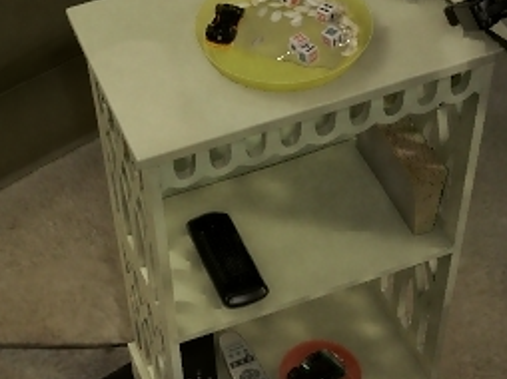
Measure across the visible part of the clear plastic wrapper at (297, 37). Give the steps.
Actual size ≈ 11.4 cm
Endpoints: (242, 23), (346, 51)
Size in the image = sqrt((346 - 242)^2 + (51 - 23)^2) = 108 px
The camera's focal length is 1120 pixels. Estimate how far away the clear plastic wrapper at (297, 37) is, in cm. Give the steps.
Depth = focal length * actual size / size in the image = 1120 * 11.4 / 108 = 118.2 cm
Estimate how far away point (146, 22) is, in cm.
123.1
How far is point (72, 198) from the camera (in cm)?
260.3
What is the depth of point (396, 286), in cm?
166.5
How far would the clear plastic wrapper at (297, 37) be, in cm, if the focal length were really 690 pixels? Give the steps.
Depth = focal length * actual size / size in the image = 690 * 11.4 / 108 = 72.8 cm
